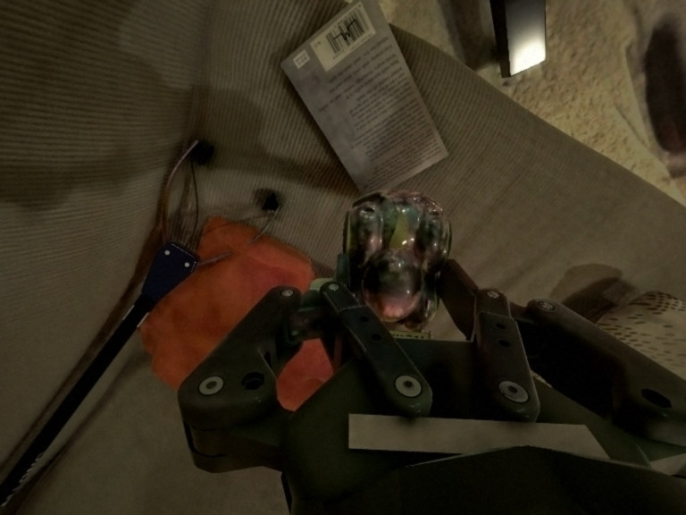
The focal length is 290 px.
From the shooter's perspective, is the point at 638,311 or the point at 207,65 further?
the point at 638,311

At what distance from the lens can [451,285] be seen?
148 millimetres

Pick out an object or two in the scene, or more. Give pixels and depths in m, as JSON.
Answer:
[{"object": "long black pole", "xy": [181, 264], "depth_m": 0.357}, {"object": "book", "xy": [395, 139], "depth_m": 0.320}]

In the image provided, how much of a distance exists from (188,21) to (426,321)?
349mm

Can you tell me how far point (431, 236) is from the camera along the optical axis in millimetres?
146

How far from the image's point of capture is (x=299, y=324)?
0.379 feet

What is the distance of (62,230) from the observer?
10.71 inches

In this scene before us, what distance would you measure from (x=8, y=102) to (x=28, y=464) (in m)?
0.416

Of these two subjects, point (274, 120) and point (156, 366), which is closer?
point (274, 120)

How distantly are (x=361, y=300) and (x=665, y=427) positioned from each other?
0.118 m

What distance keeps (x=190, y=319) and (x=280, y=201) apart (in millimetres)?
197

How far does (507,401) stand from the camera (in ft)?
0.221

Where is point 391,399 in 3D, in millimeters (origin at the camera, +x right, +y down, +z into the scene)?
(11, 33, 67)

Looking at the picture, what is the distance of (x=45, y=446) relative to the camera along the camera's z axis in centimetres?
35.4

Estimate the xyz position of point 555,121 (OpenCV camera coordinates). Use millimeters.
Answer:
(504, -324, 688)

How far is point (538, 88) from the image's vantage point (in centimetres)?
65.8

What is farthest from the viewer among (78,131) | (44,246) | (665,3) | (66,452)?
(665,3)

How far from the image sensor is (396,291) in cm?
14.6
